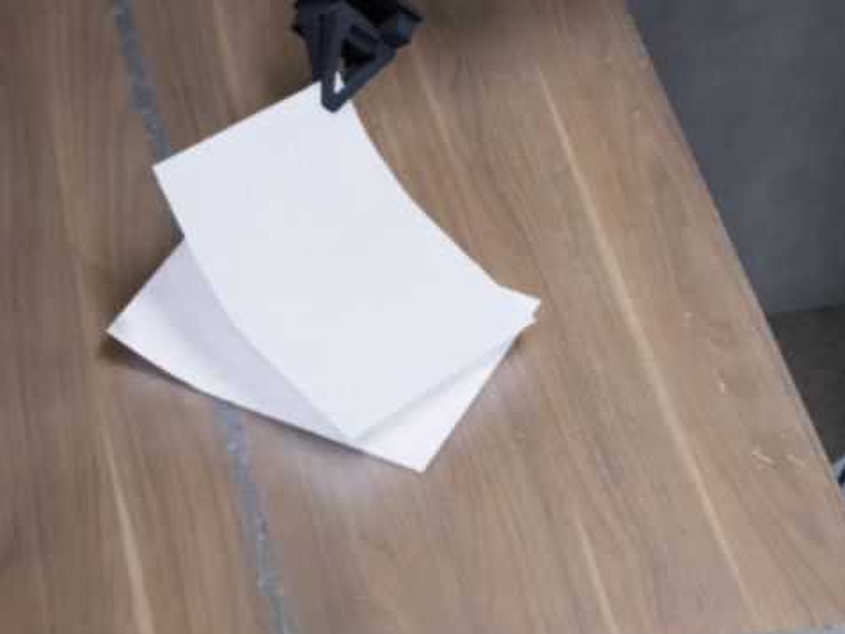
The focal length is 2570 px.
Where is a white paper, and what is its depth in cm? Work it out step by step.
Location: (249, 196)
Endpoints: (223, 130), (436, 384)
Size in pixels = sqrt((436 - 223)**2 + (384 - 130)**2) = 331 px
Physical size ~ 26.9 cm
Depth = focal length * physical size / size in pixels = 2570 * 26.9 / 331 = 208.9 cm
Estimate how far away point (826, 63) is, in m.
3.23
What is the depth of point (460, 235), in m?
2.25
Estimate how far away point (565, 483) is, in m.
2.05
